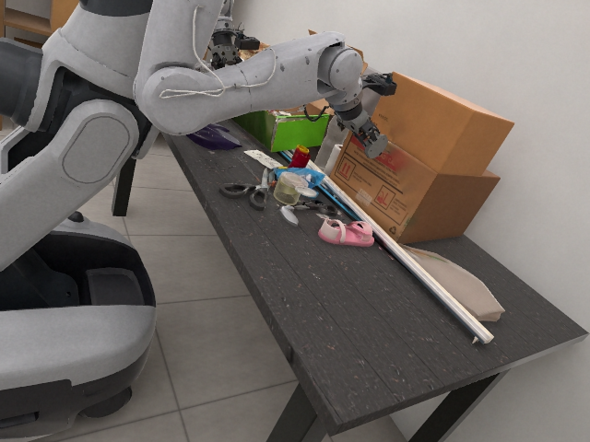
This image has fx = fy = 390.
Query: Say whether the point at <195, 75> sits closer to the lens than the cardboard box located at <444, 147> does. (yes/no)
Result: yes
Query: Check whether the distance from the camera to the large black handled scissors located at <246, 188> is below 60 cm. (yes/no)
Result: no
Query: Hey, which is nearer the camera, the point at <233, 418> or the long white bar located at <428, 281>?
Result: long white bar located at <428, 281>
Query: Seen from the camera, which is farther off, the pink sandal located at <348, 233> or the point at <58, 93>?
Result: pink sandal located at <348, 233>
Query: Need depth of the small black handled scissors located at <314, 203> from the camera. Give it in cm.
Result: 98.4
